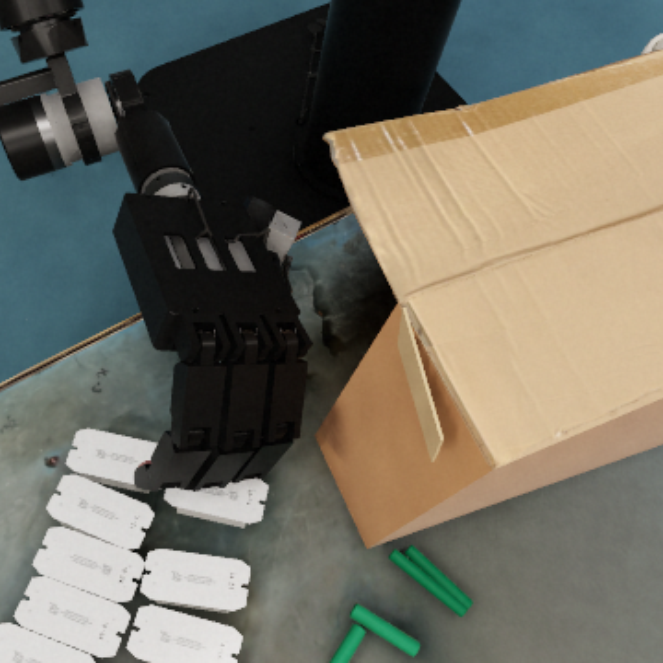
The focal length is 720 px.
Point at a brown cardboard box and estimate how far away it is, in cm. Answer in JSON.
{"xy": [592, 312], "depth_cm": 42.9}
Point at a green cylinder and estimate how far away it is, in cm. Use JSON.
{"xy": [463, 603], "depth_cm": 59.8}
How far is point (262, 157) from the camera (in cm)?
123.7
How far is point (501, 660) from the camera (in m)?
0.589
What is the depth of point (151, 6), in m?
1.983
